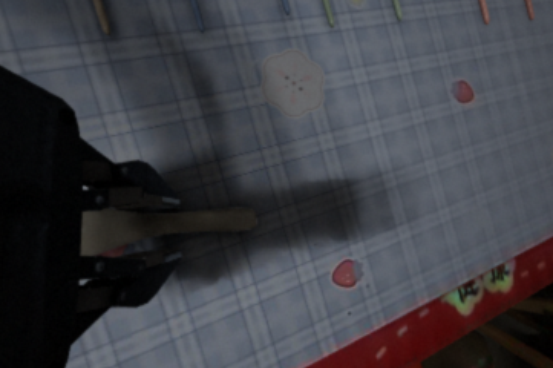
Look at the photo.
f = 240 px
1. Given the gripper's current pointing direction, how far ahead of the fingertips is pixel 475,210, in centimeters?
11.8 centimeters
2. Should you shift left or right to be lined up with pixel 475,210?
right
